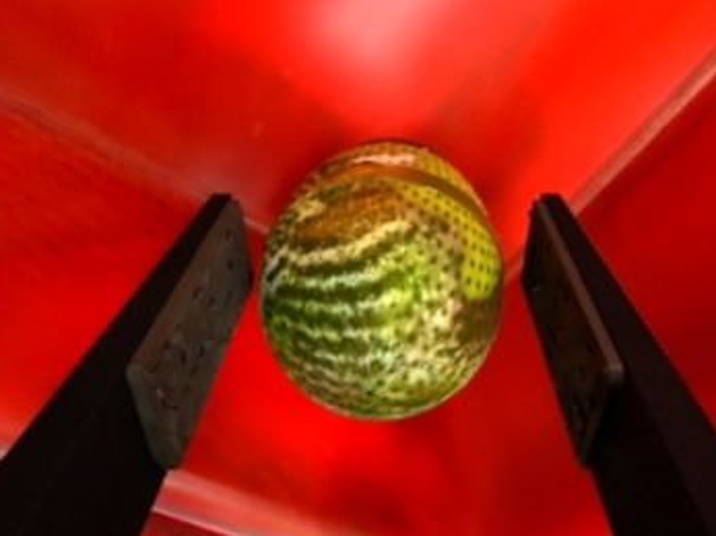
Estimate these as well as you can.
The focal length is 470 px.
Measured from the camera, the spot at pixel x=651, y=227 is 112 millimeters away.
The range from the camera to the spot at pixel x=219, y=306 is 101 millimeters.
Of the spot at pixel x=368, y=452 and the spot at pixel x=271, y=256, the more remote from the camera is the spot at pixel x=368, y=452.
